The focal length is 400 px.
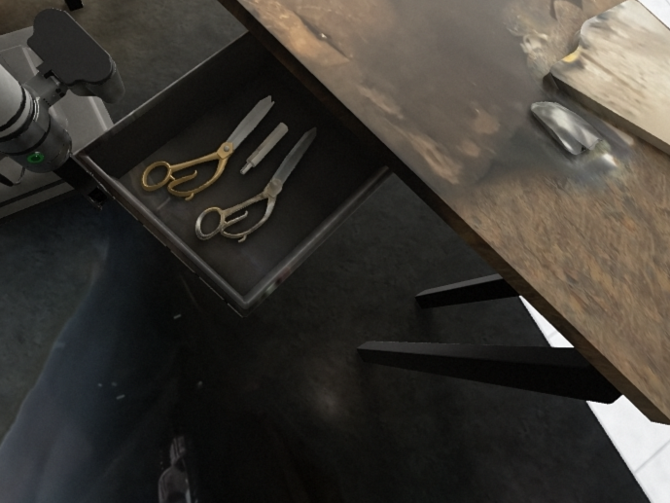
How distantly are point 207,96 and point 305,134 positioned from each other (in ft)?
0.581

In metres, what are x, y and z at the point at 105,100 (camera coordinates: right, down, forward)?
(-0.222, -0.145, 0.359)

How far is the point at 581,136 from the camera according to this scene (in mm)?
665

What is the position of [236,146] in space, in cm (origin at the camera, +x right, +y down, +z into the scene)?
(-16.8, -17.6, 65.6)

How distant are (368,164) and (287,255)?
0.740 feet

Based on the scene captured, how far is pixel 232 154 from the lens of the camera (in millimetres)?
667

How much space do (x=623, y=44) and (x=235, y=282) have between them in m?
0.736

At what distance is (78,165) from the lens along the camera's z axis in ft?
1.319

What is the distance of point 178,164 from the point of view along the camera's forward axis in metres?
0.623

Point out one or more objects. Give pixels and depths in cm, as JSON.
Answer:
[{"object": "large shears", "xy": [266, 104], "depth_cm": 69.2}, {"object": "beige slab", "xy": [613, 47], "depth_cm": 71.3}]

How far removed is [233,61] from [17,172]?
0.905m

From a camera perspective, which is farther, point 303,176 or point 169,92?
point 303,176

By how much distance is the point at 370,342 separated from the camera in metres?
1.549

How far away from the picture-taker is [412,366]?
118.6cm

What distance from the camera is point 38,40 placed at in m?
0.329

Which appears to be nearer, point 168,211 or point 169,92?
point 169,92

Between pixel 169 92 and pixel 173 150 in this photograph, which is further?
pixel 173 150

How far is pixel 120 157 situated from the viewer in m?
0.575
